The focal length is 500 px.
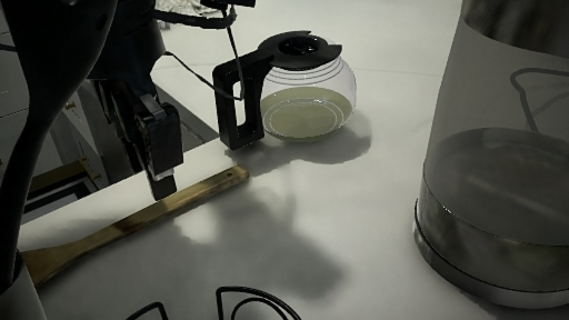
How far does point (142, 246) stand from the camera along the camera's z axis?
0.459 m

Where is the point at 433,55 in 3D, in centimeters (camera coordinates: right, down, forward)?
(22.5, -15.8, 74.8)

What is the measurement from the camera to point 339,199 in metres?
0.495

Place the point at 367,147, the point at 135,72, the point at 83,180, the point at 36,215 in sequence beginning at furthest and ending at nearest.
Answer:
the point at 83,180, the point at 36,215, the point at 367,147, the point at 135,72

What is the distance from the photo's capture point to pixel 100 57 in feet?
1.164

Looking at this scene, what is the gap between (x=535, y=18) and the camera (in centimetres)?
27.5

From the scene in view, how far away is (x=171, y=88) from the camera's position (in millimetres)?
712

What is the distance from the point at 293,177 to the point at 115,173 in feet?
3.486

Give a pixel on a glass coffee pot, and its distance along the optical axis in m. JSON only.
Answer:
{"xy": [298, 95], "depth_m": 0.532}

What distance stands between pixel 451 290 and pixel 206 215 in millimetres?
234

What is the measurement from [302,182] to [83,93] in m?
1.035

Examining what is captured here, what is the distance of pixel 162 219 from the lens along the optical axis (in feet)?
1.597

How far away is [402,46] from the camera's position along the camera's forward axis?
2.562 feet

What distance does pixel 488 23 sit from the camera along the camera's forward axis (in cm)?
29.9

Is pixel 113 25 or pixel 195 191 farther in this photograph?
pixel 195 191

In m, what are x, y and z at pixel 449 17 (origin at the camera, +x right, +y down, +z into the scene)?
(0.287, -0.248, 0.866)

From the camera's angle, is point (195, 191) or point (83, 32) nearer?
point (83, 32)

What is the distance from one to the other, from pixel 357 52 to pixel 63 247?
1.672ft

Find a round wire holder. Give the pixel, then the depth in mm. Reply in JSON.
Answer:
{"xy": [248, 289], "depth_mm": 306}

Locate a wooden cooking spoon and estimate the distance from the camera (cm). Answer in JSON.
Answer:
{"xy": [50, 266], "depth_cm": 43.5}
